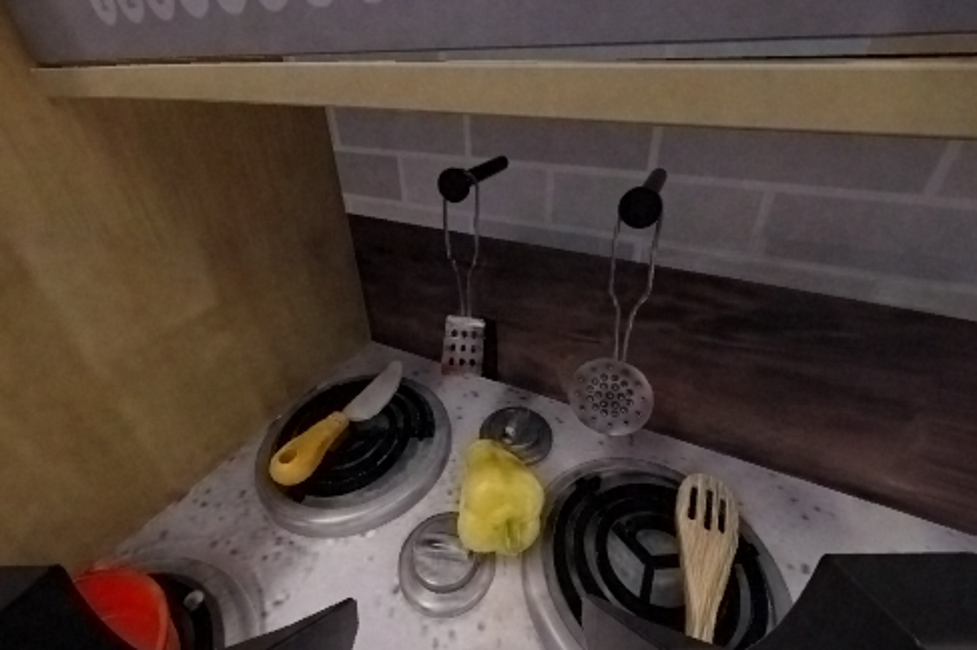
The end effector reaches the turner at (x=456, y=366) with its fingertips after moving 13 millimetres left, 19 millimetres up and 150 millimetres forward.
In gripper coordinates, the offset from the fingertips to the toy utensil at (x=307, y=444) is 105 millimetres left, 21 millimetres down and 122 millimetres forward.
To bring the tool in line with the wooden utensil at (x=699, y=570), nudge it right.
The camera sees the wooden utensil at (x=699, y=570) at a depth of 200 millimetres.
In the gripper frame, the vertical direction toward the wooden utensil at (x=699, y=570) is down.
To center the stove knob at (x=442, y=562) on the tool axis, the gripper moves 17 millimetres left and 59 millimetres down.
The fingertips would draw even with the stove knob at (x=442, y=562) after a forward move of 71 millimetres.
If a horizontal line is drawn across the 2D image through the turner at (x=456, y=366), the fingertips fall below it.
